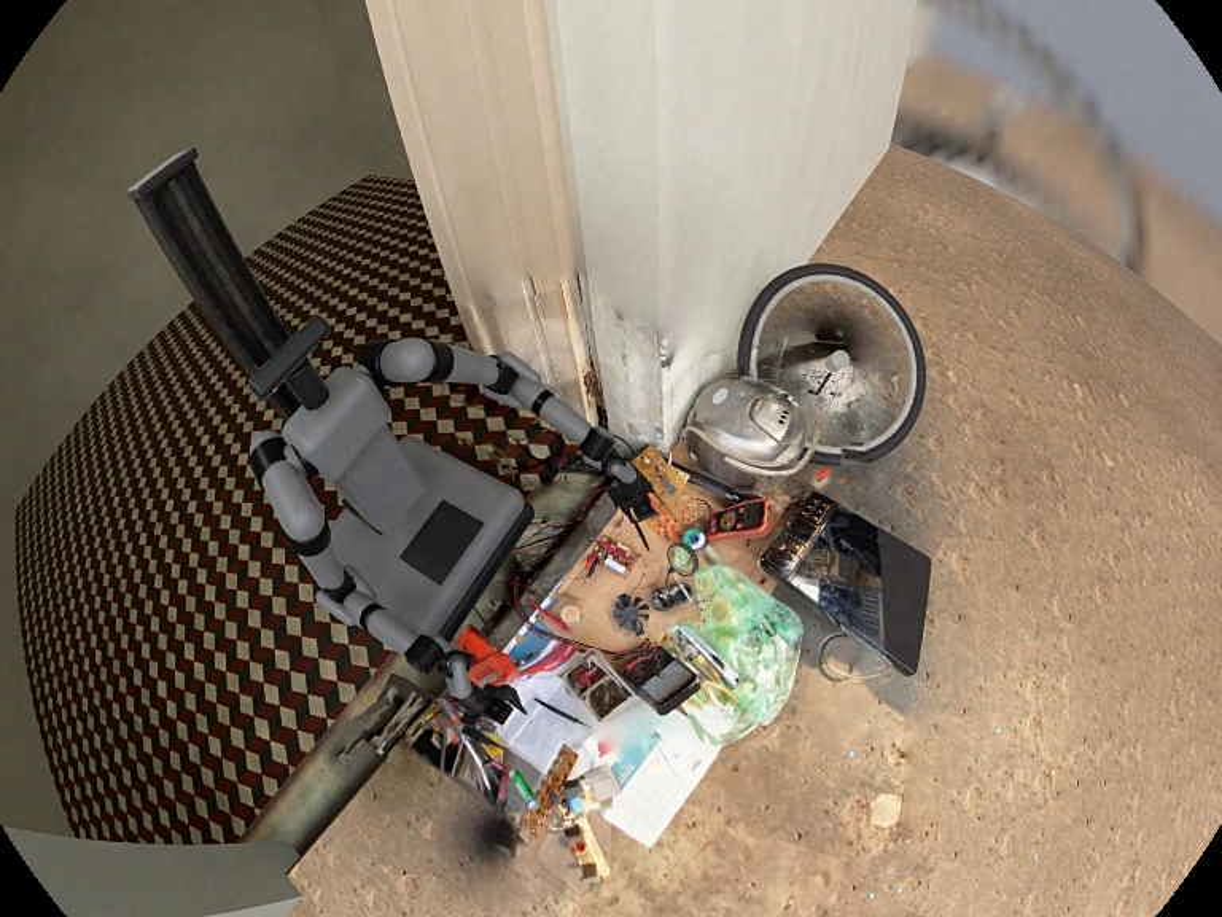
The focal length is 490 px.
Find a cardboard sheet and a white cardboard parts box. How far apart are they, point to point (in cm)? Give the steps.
Cardboard sheet: pixel (594, 608), depth ≈ 114.9 cm
White cardboard parts box: pixel (592, 693), depth ≈ 94.1 cm
Offset in the image plane ≈ 12.4 cm
Depth offset = 114.9 - 94.1 = 20.8 cm
Total distance = sqrt(offset in the image plane^2 + depth offset^2) = sqrt(12.4^2 + 20.8^2) = 24.2 cm
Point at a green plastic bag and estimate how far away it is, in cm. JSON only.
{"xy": [743, 613], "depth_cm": 108.9}
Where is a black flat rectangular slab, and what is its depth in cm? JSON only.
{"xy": [882, 594], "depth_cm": 105.7}
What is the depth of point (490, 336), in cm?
146.8
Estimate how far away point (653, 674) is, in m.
0.982
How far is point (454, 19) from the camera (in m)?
0.624
